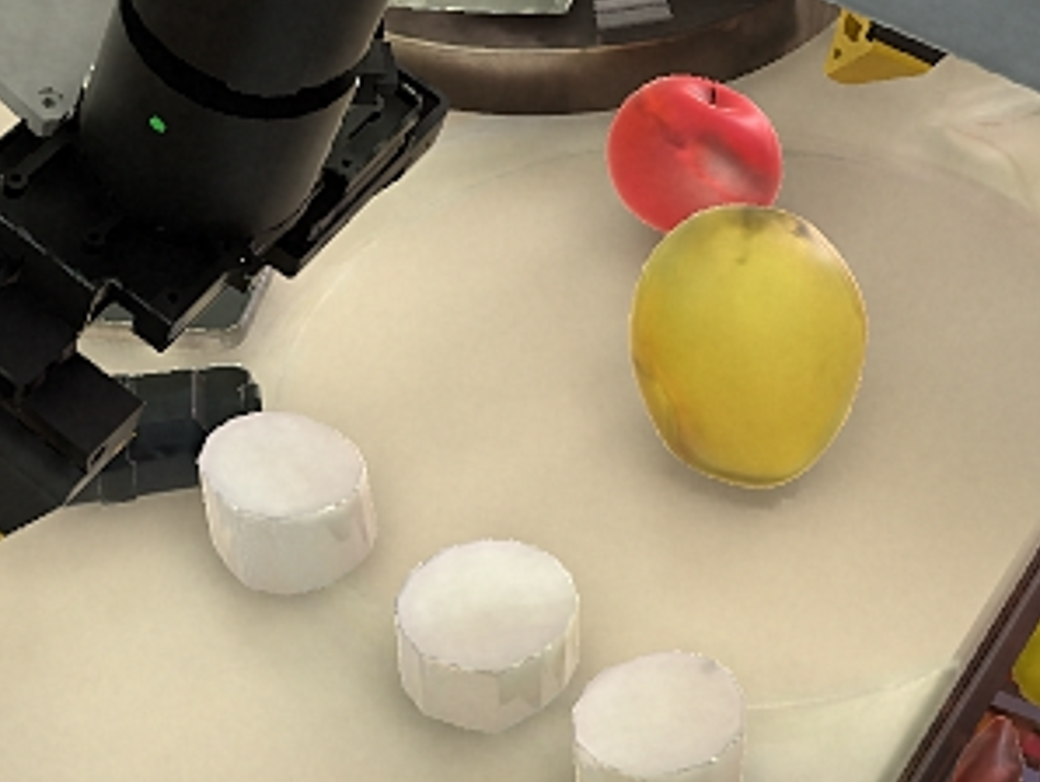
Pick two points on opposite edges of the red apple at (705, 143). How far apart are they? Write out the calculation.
Physical size: about 7.1 cm
Endpoints: (607, 171), (770, 126)
Apparent size = sqrt((770 - 607)^2 + (171 - 126)^2) = 169 px
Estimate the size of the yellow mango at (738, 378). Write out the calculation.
Physical size: about 10.4 cm
Endpoints: (719, 477), (772, 209)
Apparent size = sqrt((772 - 719)^2 + (477 - 209)^2) = 273 px
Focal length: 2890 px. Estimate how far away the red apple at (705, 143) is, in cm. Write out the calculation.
Depth = focal length * physical size / apparent size = 2890 * 7.1 / 169 = 121.4 cm
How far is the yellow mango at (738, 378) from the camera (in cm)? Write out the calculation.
Depth = focal length * physical size / apparent size = 2890 * 10.4 / 273 = 110.1 cm
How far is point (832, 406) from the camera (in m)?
1.10
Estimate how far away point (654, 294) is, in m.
1.11
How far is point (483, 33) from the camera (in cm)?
131.8
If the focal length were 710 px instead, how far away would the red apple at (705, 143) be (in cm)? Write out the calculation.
Depth = focal length * physical size / apparent size = 710 * 7.1 / 169 = 29.8 cm
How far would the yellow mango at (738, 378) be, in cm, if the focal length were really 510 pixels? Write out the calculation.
Depth = focal length * physical size / apparent size = 510 * 10.4 / 273 = 19.4 cm
